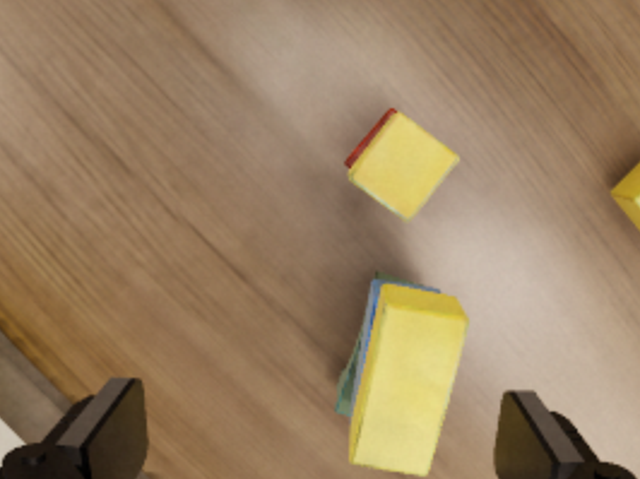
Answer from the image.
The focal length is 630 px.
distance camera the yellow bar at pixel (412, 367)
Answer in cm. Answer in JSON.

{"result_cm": 20.4}

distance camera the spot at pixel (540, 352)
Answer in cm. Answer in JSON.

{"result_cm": 29.1}

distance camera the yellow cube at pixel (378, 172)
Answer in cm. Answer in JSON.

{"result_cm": 22.4}

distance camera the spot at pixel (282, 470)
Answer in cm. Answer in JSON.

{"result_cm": 30.9}

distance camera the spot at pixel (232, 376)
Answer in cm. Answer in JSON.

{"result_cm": 30.2}

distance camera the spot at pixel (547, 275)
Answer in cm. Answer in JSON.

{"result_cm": 28.5}

